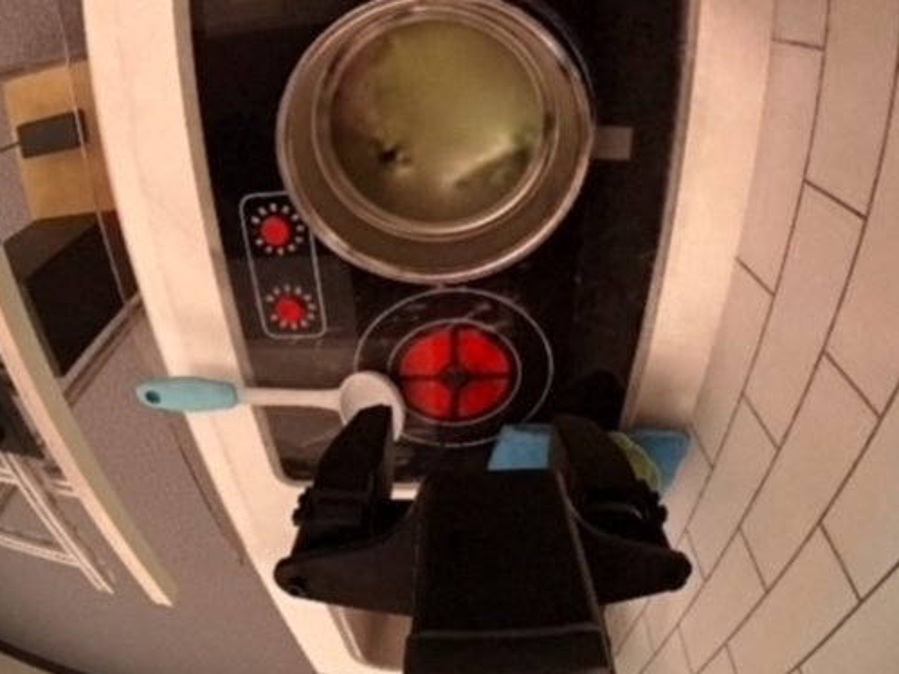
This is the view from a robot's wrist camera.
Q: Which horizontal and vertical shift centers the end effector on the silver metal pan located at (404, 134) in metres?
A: left: 0.03 meters / up: 0.10 meters
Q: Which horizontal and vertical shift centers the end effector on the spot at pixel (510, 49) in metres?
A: right: 0.01 meters / up: 0.13 meters
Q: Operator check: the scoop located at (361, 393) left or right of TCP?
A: left
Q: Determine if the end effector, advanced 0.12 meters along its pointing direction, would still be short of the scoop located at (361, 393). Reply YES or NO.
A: NO
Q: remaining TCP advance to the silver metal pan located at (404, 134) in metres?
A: 0.05 meters
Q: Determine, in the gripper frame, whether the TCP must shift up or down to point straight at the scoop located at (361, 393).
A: down
